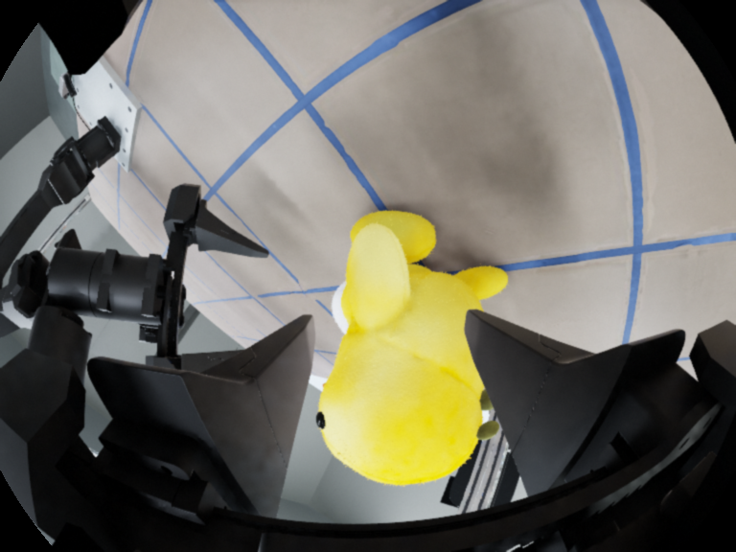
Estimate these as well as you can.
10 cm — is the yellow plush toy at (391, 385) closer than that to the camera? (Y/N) N.
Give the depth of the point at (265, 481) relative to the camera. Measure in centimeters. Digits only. 5.6
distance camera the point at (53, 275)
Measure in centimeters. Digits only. 12.8
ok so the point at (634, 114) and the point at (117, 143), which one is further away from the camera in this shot point at (117, 143)
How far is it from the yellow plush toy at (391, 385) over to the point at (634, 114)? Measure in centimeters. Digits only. 24.7
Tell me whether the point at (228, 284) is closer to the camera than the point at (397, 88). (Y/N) N.
